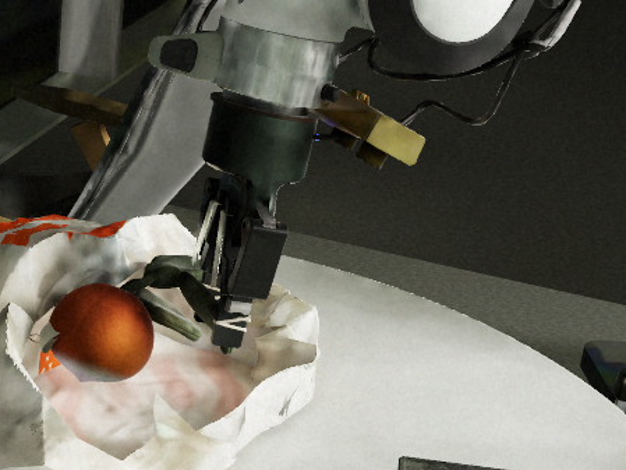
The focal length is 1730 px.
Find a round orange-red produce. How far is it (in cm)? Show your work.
Pixel: (103, 313)
Edge pixels: (106, 283), (146, 363)
Size in the image = sqrt((146 - 106)^2 + (363 - 283)^2) = 89 px
Actual size ≈ 6.6 cm
Distance from the camera = focal length * actual size / size in the image = 1730 * 6.6 / 89 = 128.3 cm
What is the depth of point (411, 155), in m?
1.198
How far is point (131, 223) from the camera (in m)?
1.386
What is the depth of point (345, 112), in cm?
120.4
